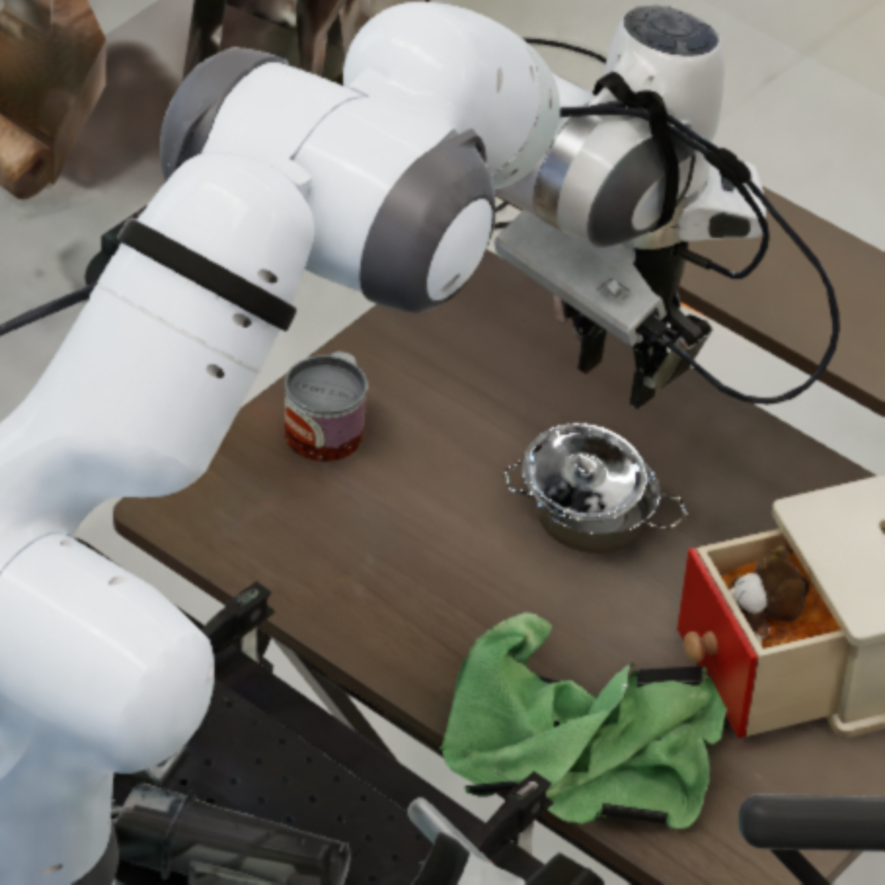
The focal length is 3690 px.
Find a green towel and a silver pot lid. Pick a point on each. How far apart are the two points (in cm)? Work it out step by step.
Green towel: pixel (622, 763), depth ~ 269.6 cm
Silver pot lid: pixel (558, 457), depth ~ 289.9 cm
Gap in the image plane ~ 21.5 cm
Depth gap = 289.9 - 269.6 = 20.3 cm
Total distance = sqrt(gap in the image plane**2 + depth gap**2) = sqrt(21.5**2 + 20.3**2) = 29.6 cm
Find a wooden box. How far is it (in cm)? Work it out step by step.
Position in the image: (850, 525)
Edge pixels: (780, 499), (780, 727)
Span in pixels = 727 - 499 = 228 px
True span ~ 17.0 cm
Distance from the camera = focal length * true span / span in pixels = 3690 * 17.0 / 228 = 275.1 cm
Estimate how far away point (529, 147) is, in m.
2.357
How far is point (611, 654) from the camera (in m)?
2.791
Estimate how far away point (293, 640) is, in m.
2.798
